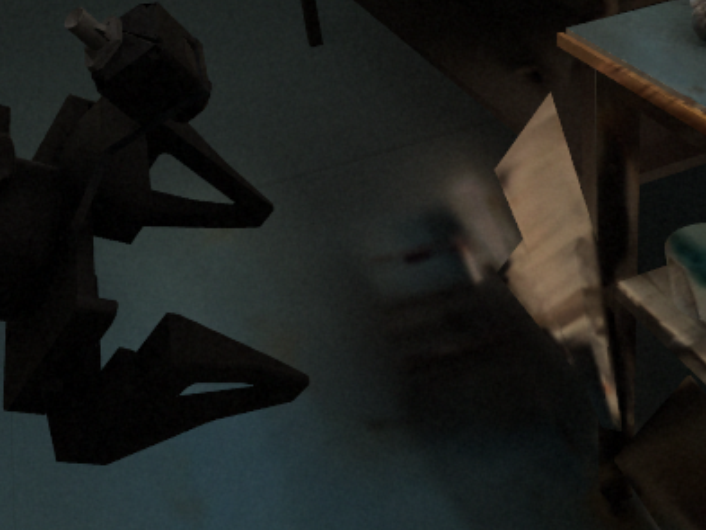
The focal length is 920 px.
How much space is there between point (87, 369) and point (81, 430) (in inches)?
0.96

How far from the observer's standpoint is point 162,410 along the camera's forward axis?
1.127ft

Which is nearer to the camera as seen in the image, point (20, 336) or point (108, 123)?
point (108, 123)

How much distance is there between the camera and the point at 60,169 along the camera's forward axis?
0.325 metres

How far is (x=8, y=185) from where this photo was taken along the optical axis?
1.003ft

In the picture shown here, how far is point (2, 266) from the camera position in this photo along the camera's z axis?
30.5cm

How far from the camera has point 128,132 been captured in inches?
11.37

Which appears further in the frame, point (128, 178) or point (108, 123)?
point (128, 178)

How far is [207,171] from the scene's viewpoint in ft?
1.278

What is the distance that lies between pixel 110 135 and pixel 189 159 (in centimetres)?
9.0

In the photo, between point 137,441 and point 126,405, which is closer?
point 126,405

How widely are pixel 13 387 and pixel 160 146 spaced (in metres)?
0.109

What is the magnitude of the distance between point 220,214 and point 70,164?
0.335 ft

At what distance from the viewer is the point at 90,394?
32.6 centimetres

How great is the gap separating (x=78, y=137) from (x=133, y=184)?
27 mm

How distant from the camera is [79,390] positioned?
0.330m

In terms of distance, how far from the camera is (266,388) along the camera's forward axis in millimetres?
349

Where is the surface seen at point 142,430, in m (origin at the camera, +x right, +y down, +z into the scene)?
(-0.074, 0.058, 0.334)

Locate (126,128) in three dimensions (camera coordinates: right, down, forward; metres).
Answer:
(-0.070, -0.043, 0.290)

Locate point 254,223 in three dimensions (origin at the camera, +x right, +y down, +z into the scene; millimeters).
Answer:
(-44, -19, 420)

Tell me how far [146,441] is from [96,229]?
7.7cm
